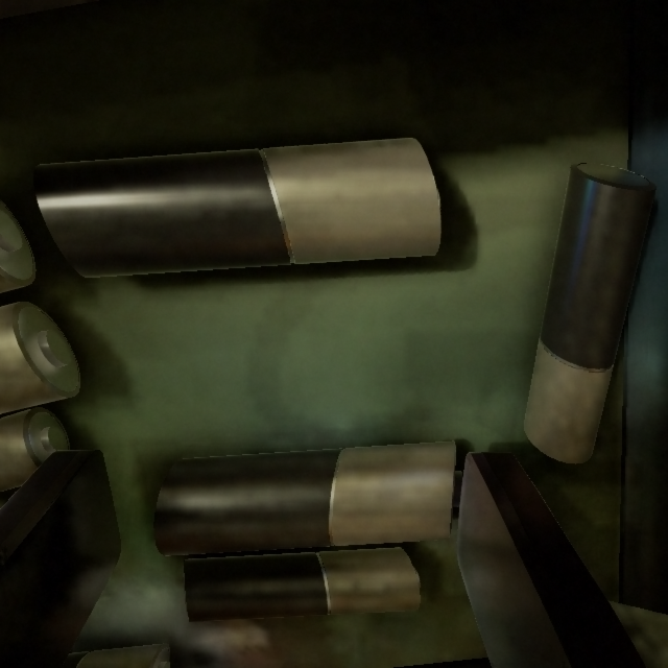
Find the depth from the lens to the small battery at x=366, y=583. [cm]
Looks like 8.3 cm.
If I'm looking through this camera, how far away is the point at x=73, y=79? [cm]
Roughly 6.5 cm from the viewpoint.
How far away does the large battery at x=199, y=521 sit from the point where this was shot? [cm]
7.4 cm, roughly.
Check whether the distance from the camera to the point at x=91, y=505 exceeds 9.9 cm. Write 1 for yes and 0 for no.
0
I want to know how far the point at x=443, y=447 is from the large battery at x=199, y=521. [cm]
approx 4.0 cm
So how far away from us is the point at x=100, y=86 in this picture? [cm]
Its depth is about 6.6 cm.
